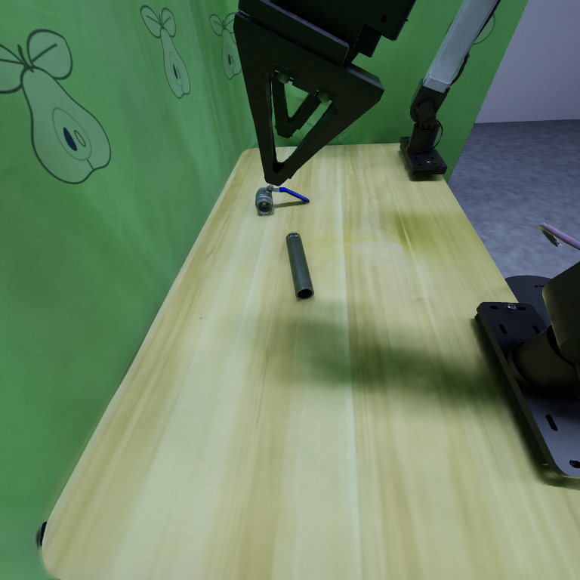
If I'm looking through this camera, how far away is the silver ball valve @ (264, 199)? A rough figure will do. Say it as you would aloud.
fifty-six centimetres
The silver metal pipe @ (296, 251) is how far from the camera? A rough figure will do. Say it as you would aloud.
forty-six centimetres
Can you tell how much farther the camera is from pixel (339, 192) than from pixel (112, 490)? A rough figure will do. Say it as you would aloud.
thirty-seven centimetres
does pixel (247, 221) sit further than 40 centimetres away from the lens
yes
